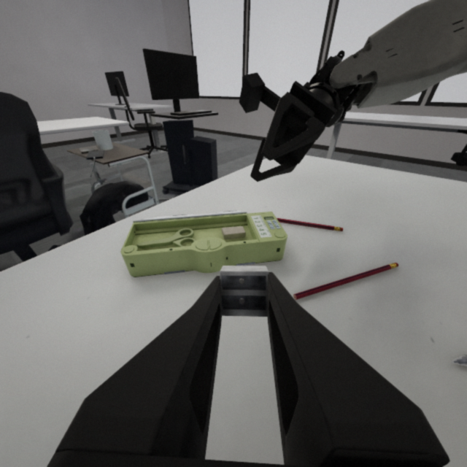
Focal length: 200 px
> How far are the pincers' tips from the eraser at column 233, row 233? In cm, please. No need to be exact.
Estimated at 22 centimetres.
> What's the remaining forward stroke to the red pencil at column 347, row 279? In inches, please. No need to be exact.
Roughly 6 inches ahead of the tips.
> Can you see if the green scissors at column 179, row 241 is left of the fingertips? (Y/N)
Y.
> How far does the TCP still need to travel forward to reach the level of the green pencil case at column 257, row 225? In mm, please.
The green pencil case at column 257, row 225: 221 millimetres.
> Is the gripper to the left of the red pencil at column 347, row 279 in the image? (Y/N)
Y.
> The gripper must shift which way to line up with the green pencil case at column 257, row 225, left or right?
Right, no doubt.
